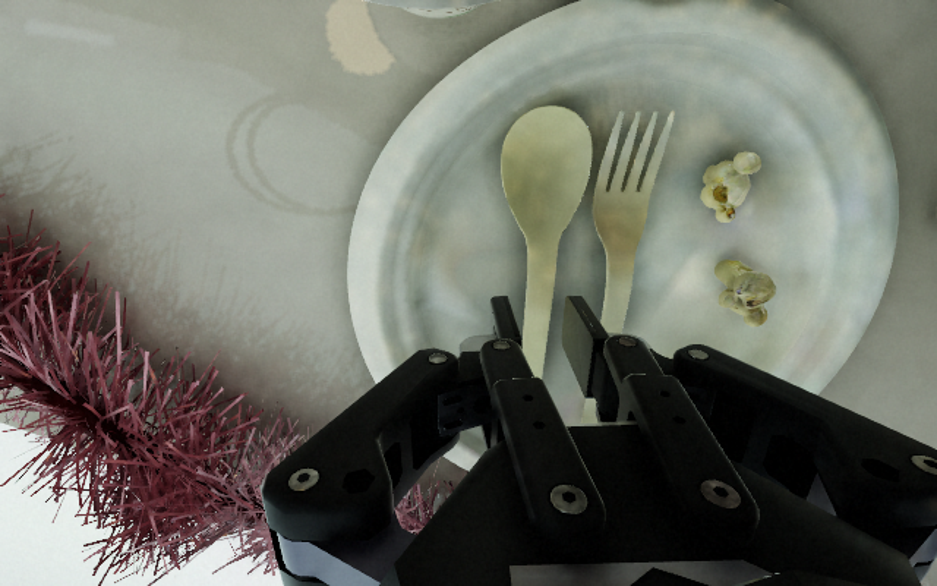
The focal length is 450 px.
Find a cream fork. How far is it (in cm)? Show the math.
Pixel: (625, 217)
Opposite edges: (593, 210), (645, 222)
Apparent span = sqrt((645 - 593)**2 + (222 - 210)**2) = 53 px
True span ~ 2.3 cm
Distance from the camera = focal length * true span / apparent span = 450 * 2.3 / 53 = 19.5 cm
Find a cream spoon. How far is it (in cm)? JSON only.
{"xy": [548, 205], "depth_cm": 18.1}
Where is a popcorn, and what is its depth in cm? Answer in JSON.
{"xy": [716, 194], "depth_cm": 17.5}
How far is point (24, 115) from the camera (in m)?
0.17
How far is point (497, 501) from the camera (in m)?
0.08
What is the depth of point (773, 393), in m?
0.10
